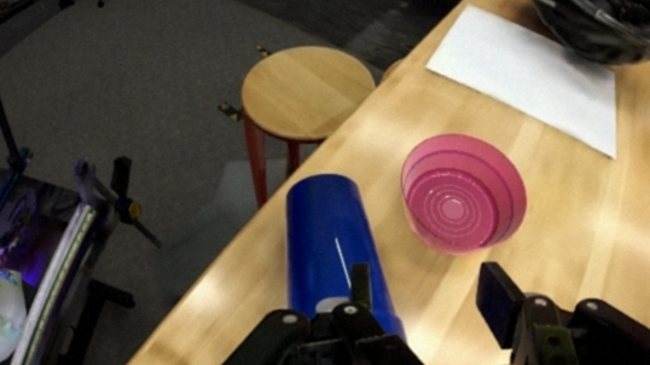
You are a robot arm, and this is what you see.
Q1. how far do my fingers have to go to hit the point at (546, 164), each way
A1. 19.8 cm right; 1.3 cm up; 25.6 cm forward

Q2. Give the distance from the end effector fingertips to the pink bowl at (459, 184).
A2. Around 23.9 cm

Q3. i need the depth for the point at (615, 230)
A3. Around 36.1 cm

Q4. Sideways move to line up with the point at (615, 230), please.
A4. 27.3 cm right

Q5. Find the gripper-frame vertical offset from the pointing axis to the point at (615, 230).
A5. 5.1 cm down

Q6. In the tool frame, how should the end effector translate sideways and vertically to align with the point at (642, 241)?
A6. 31.3 cm right; 6.4 cm down

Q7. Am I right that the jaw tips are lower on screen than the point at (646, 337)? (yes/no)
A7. No

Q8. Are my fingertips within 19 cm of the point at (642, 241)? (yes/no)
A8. No

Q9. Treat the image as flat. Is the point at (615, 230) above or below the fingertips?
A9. Above

